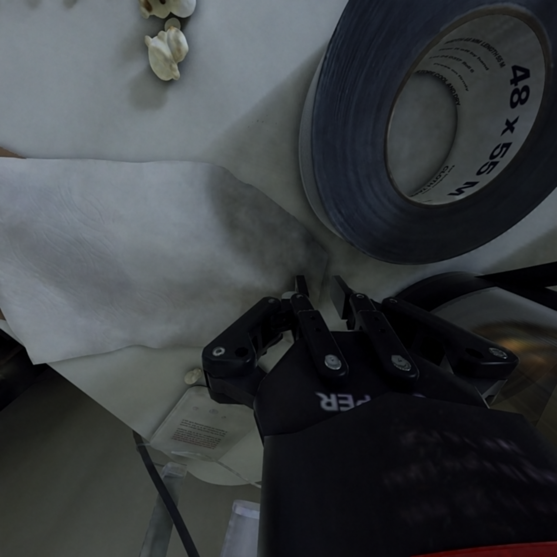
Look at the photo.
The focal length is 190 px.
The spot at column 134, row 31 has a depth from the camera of 11.0 cm.
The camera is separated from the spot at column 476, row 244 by 12.6 cm.
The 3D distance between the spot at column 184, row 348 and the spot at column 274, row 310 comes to 15.9 cm.
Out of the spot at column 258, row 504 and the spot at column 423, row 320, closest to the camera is the spot at column 423, row 320.
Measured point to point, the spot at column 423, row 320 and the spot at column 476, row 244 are 7.4 cm apart.
